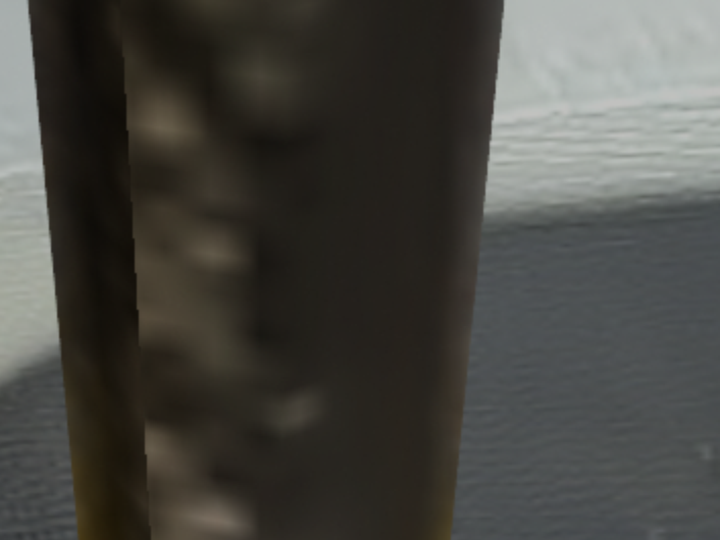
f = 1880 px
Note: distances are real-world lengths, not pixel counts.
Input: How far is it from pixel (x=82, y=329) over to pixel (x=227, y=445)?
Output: around 0.5 centimetres
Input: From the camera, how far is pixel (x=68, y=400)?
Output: around 5.3 centimetres
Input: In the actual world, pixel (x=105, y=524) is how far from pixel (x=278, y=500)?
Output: around 0.7 centimetres
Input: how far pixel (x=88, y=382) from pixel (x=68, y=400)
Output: around 0.2 centimetres
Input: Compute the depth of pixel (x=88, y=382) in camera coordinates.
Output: around 5.1 centimetres
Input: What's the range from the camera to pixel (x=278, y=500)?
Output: around 5.1 centimetres
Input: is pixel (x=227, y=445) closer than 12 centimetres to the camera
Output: yes
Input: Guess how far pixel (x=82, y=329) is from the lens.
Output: around 5.0 centimetres
